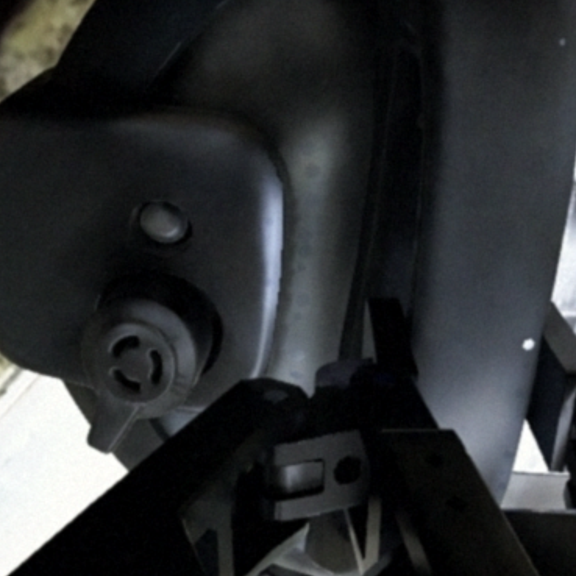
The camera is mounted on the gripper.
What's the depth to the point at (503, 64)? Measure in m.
0.147 m
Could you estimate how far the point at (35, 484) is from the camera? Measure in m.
0.574 m
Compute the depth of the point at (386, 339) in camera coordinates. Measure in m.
0.147 m
